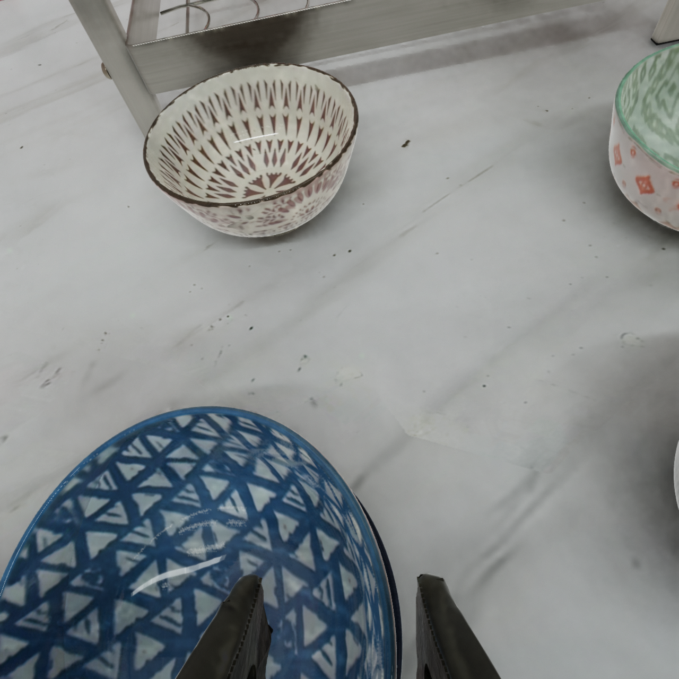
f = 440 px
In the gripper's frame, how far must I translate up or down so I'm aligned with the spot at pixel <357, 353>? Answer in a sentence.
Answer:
The up/down offset of the spot at pixel <357, 353> from the tool axis, in the end effector's frame, is 1.5 centimetres down.
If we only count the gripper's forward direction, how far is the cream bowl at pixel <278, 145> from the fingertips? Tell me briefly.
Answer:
Estimated 24.5 centimetres.
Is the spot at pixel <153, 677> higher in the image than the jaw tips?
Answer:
No.
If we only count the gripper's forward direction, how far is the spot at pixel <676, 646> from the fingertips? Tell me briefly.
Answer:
Estimated 3.5 centimetres.
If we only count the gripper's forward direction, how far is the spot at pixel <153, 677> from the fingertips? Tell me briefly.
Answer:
Estimated 2.2 centimetres.
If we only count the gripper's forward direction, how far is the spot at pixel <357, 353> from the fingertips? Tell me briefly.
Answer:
Estimated 14.2 centimetres.
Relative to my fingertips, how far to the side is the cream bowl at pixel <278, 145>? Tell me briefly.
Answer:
Roughly 4.0 centimetres to the left.
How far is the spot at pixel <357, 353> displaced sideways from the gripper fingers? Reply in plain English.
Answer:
Roughly 0.8 centimetres to the right for the spot at pixel <357, 353>.
